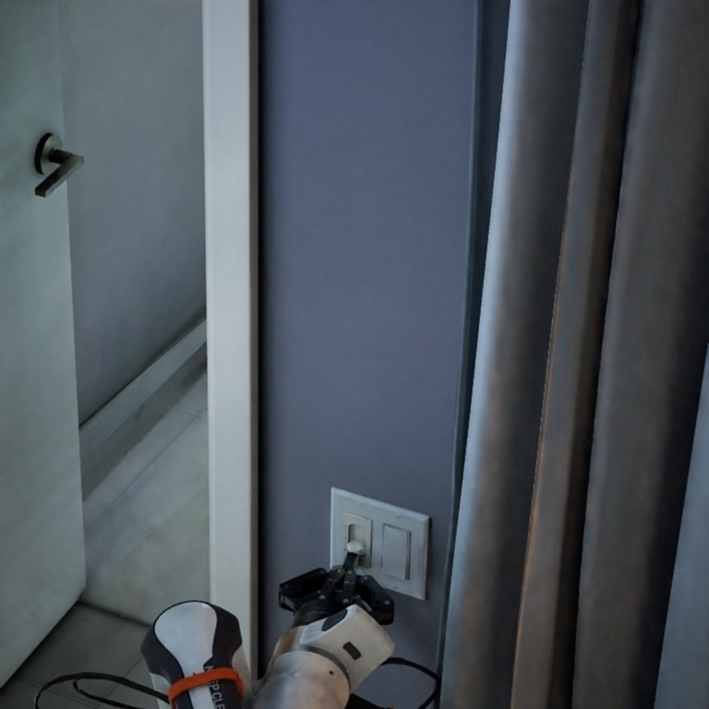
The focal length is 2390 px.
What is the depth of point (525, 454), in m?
2.312
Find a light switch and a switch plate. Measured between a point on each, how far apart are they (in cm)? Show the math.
Light switch: pixel (394, 546), depth ≈ 258.8 cm
Switch plate: pixel (371, 523), depth ≈ 258.8 cm
Gap in the image plane ≈ 3.5 cm
Depth gap = 258.8 - 258.8 = 0.0 cm
Straight-line distance = √(gap in the image plane² + depth gap²) = √(3.5² + 0.0²) = 3.5 cm
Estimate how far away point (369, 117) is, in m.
2.332
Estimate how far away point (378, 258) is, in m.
2.413
